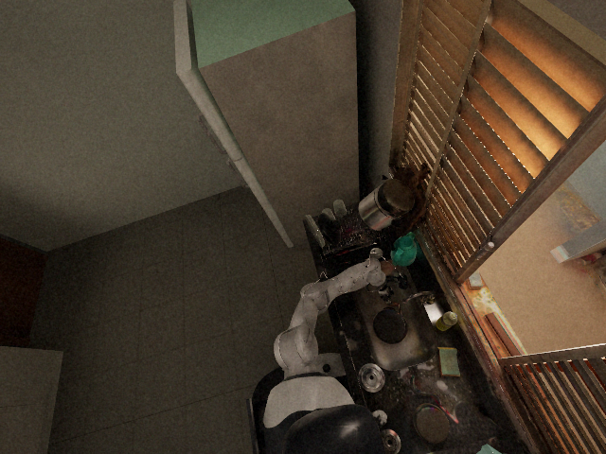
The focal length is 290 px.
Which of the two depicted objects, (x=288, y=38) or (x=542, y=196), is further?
(x=288, y=38)

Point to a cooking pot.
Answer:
(392,193)

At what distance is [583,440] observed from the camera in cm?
76.0

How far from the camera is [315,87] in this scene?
1240 millimetres

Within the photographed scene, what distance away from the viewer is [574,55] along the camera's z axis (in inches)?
18.04

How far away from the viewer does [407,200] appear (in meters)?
1.267

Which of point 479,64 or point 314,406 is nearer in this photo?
point 479,64

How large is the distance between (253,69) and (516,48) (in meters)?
0.858

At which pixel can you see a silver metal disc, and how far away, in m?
(368, 370), 1.288 m

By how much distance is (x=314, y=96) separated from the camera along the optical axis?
1.279 metres

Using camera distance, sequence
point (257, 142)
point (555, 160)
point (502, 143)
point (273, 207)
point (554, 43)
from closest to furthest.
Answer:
point (554, 43)
point (555, 160)
point (502, 143)
point (257, 142)
point (273, 207)

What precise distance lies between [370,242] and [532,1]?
1160 mm

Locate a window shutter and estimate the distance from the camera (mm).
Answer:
(547, 122), 544 mm

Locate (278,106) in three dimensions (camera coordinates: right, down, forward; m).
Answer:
(-0.107, -0.534, 1.275)

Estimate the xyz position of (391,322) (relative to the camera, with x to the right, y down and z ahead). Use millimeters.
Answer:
(447, 481, 1456)

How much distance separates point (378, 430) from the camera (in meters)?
0.586

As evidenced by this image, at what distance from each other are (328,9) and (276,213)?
47.49 inches

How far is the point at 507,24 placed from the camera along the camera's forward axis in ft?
1.910

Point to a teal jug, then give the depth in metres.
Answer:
(398, 254), 1.343 metres

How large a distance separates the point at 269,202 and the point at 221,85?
2.837 feet

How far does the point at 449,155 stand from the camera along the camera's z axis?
0.971 metres
